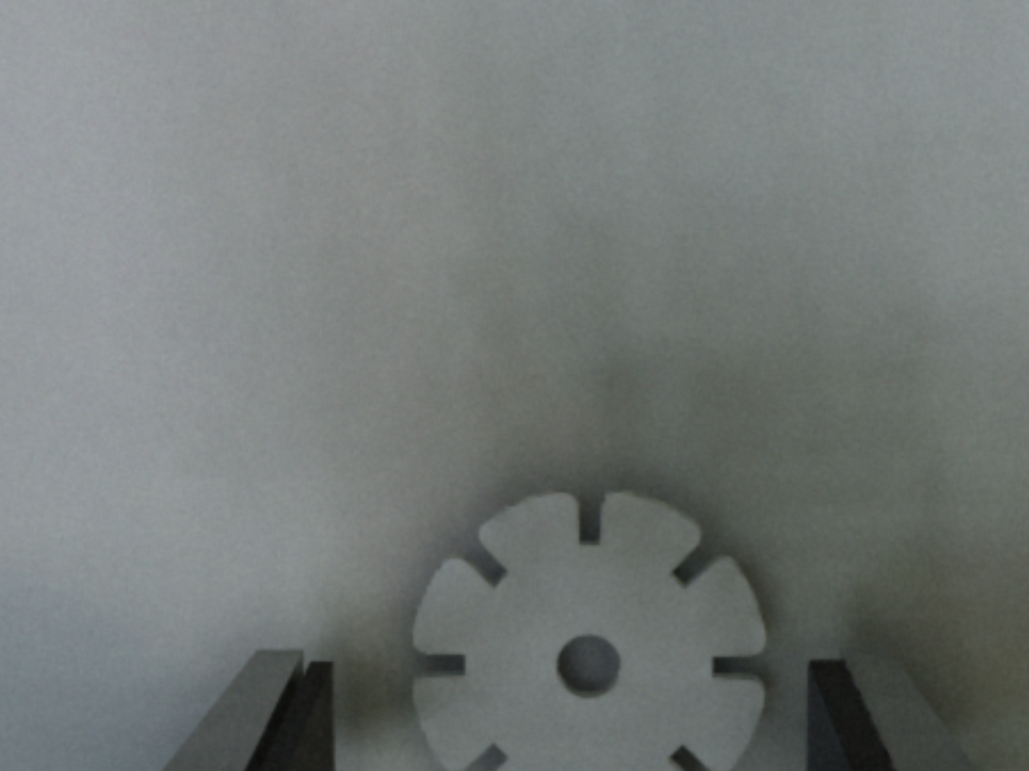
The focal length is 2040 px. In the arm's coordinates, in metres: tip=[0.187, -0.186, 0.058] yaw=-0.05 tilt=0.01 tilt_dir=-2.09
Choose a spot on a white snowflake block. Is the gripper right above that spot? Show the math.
White snowflake block: pixel (576, 740)
Spot straight below the gripper: (572, 698)
Error right in the picture ≈ 0.000 m
Error up in the picture ≈ -0.004 m
Picture right, in the arm's axes = (cos(yaw), sin(yaw)) = (cos(-0.05), sin(-0.05)) = (0.999, -0.050)
Picture up, in the arm's axes = (-sin(yaw), cos(yaw)) = (0.050, 0.999)
Move = error right × picture right + error up × picture up = 0.000 × (0.999, -0.050) + (-0.004) × (0.050, 0.999) = (0.000, -0.004) m
Target = tip + move = (0.187, -0.186) + (0.000, -0.004) = (0.187, -0.190) m
Length of the move = √(0.000² + (-0.004)²) = 0.004 m
Lined up (within 0.02 m)? 0.004 < 0.02, so yes
